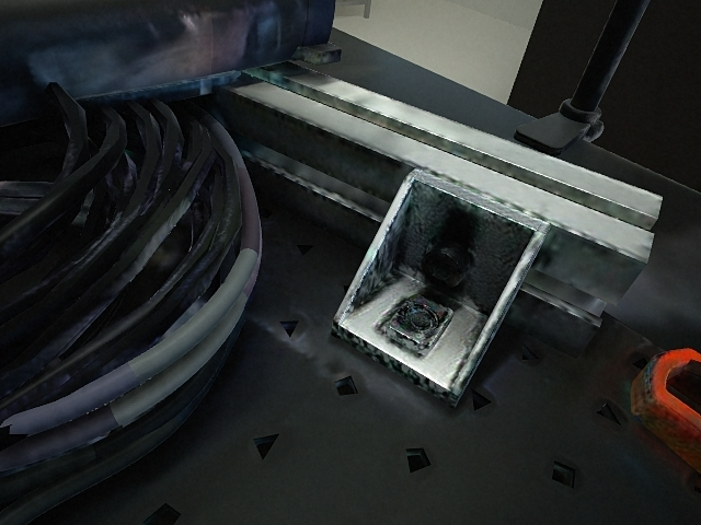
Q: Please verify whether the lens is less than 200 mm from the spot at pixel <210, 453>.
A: Yes
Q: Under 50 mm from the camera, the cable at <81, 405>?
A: No
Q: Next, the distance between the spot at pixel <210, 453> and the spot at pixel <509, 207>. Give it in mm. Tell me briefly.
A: Roughly 96 mm in a straight line.
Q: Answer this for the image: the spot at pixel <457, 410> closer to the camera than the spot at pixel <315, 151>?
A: Yes
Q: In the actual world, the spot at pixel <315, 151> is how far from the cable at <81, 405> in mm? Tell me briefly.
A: Around 101 mm, point to point.
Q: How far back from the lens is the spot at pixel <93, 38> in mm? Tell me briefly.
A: Approximately 126 mm.
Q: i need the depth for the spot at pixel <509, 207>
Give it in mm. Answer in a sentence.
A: I'd say 120 mm.
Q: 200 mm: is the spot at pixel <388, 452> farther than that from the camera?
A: No
